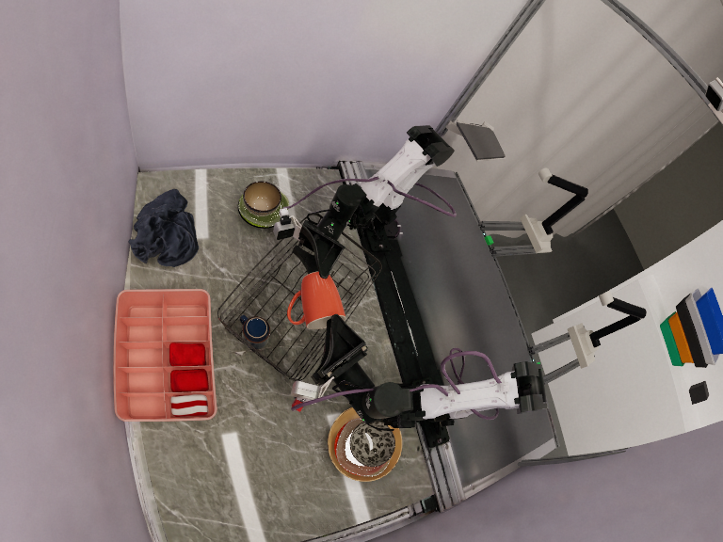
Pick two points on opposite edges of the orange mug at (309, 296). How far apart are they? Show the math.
Real size ≈ 11.6 cm
Opposite edges: (303, 277), (321, 329)
Apparent size = √((321 - 303)² + (329 - 277)²) = 55 px
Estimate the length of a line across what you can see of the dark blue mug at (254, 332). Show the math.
Real size ≈ 6.3 cm
Opposite edges: (242, 331), (270, 334)
Apparent size = √((270 - 242)² + (334 - 331)²) = 28 px
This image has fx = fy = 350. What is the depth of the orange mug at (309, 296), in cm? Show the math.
Depth = focal length × real size / apparent size = 350 × 11.6 / 55 = 73.8 cm
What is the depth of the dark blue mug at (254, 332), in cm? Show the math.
Depth = focal length × real size / apparent size = 350 × 6.3 / 28 = 78.8 cm
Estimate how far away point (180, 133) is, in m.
0.905
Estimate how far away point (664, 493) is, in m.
0.337
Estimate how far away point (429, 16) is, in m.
0.764
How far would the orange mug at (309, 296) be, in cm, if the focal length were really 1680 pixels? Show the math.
Depth = focal length × real size / apparent size = 1680 × 11.6 / 55 = 354.3 cm
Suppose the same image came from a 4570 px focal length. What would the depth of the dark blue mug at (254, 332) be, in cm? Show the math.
Depth = focal length × real size / apparent size = 4570 × 6.3 / 28 = 1028.2 cm
